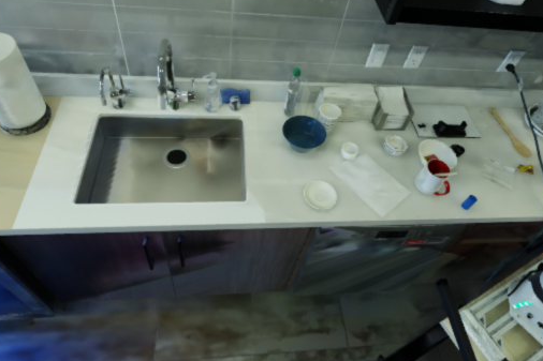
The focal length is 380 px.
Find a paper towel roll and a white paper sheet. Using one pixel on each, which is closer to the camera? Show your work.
Paper towel roll: at (5, 89), depth ~ 122.9 cm
White paper sheet: at (355, 178), depth ~ 144.6 cm
Comparison: 122.9 < 144.6
Closer: paper towel roll
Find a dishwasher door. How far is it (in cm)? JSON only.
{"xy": [341, 268], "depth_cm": 165.5}
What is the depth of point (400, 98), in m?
1.634
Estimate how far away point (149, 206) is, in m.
1.265
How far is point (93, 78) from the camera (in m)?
1.478
